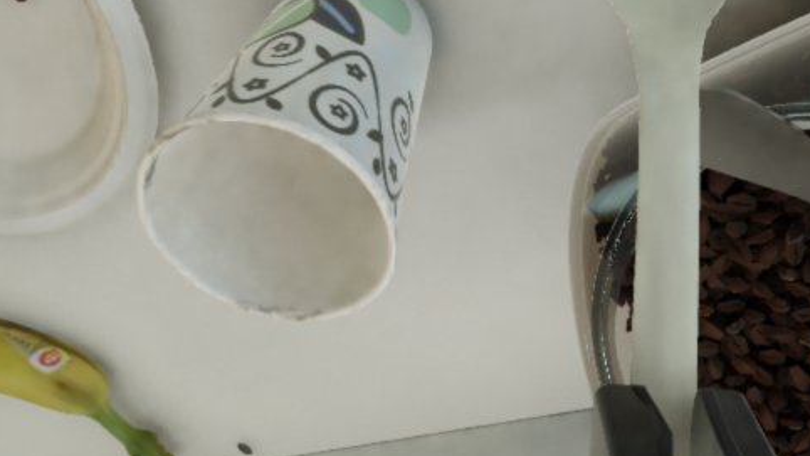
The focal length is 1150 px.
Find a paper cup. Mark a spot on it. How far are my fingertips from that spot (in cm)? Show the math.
Where the fingertips would meet: pixel (660, 451), depth ≈ 17.2 cm
Paper cup: pixel (296, 132), depth ≈ 34.5 cm
Ahead = object depth - fingertip depth = 34.5 - 17.2 = 17.3 cm
Right of the fingertips ≈ -8.2 cm
Down from the fingertips ≈ -7.5 cm
Total distance = √(ahead² + right² + down²) = √(17.3² + (-8.2)² + (-7.5)²) = 20.6 cm
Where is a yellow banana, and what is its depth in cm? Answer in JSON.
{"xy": [51, 369], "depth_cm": 62.2}
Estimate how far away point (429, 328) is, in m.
0.574
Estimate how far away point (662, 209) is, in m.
0.174
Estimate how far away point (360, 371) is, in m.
0.608
